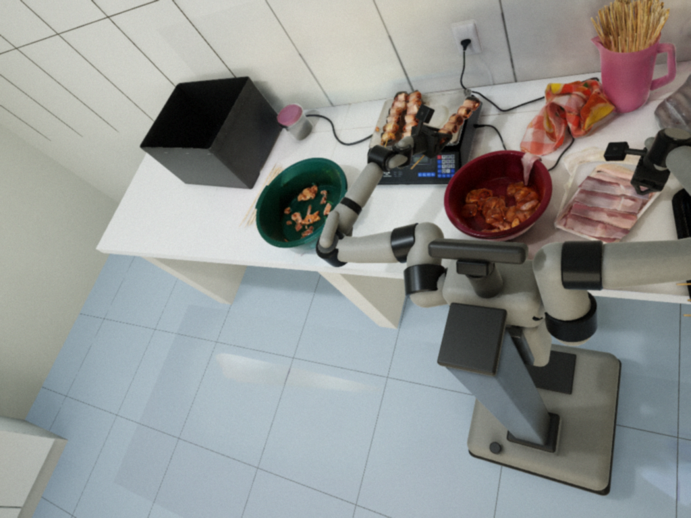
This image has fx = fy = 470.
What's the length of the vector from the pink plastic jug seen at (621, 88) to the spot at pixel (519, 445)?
~1.19m

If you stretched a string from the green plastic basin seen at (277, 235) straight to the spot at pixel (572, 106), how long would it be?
~1.02m

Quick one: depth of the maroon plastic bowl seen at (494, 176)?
~1.42m

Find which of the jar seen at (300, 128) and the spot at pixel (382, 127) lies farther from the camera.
the jar seen at (300, 128)

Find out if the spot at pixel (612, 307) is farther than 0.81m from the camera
yes

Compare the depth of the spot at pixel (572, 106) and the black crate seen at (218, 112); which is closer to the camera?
the spot at pixel (572, 106)

